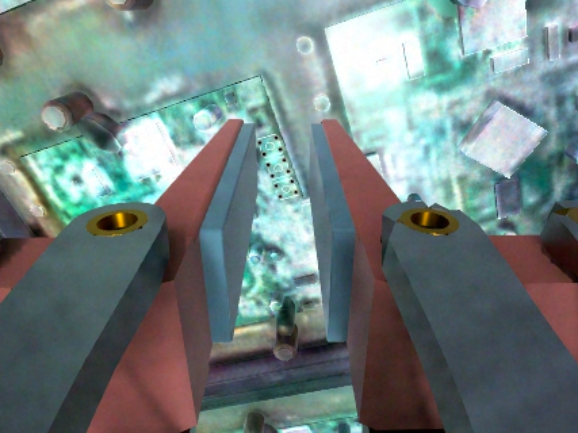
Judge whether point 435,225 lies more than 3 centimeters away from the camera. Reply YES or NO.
YES.
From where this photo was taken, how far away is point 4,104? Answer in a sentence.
The distance from the camera to point 4,104 comes out to 14.3 centimeters.
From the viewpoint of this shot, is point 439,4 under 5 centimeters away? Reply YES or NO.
NO.
